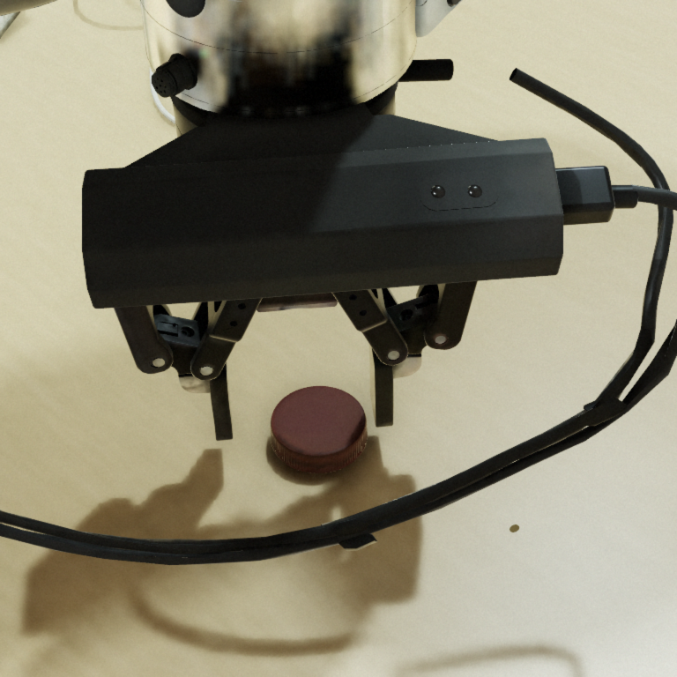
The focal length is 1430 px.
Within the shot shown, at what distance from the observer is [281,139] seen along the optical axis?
42.7 cm

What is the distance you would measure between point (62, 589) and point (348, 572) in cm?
11.1

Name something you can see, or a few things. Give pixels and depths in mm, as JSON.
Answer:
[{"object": "dark red bottle cap", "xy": [306, 425], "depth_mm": 594}]

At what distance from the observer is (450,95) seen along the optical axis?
0.78 m

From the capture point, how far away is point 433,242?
0.41 meters

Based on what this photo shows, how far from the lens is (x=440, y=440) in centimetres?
60.2

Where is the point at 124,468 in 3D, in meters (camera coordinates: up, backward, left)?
(-0.054, -0.594, 0.089)

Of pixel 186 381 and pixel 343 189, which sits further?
pixel 186 381

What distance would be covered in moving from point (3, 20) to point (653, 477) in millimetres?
472

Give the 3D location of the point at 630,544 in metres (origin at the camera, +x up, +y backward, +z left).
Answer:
(-0.081, -0.562, -0.115)

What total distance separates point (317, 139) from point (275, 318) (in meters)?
0.24

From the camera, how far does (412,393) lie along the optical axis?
24.48 inches

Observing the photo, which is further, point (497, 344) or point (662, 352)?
point (497, 344)

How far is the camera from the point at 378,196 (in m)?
0.41

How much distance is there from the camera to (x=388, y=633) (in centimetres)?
53.4

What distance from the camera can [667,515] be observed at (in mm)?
572

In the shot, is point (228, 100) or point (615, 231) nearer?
point (228, 100)

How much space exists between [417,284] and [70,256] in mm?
315
